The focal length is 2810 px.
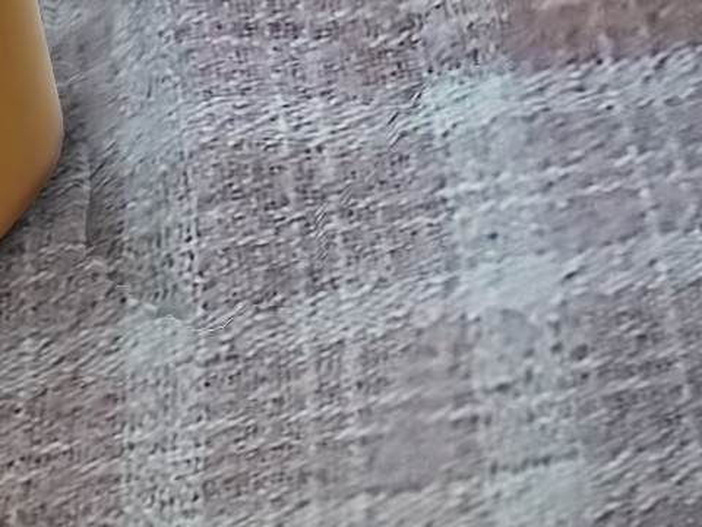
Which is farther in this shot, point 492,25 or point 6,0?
point 492,25

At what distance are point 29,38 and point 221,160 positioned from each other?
3.5cm

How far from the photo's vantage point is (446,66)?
1.477ft

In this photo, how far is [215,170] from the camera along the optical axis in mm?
434

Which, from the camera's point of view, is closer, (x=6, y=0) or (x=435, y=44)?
(x=6, y=0)

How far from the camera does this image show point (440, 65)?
451 mm

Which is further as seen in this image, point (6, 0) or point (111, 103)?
point (111, 103)

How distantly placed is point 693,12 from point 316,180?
0.218ft

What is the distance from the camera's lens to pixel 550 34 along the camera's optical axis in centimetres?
44.8

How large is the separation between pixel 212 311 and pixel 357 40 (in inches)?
2.39

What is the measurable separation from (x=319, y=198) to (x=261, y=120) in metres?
0.02

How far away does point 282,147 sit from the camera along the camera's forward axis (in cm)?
43.7

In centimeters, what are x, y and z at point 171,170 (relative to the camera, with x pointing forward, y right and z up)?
(43.5, -2.8, 1.4)

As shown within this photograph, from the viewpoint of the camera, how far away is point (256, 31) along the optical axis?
0.45m

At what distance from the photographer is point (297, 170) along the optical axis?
434 mm

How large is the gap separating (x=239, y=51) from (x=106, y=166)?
2.8cm

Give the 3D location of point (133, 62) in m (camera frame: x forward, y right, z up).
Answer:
(0.456, -0.035, 0.033)

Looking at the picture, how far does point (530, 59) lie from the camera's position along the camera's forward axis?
1.467 ft

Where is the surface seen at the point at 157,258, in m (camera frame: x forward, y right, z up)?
(0.427, -0.029, 0.001)

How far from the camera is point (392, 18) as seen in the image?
1.496 feet
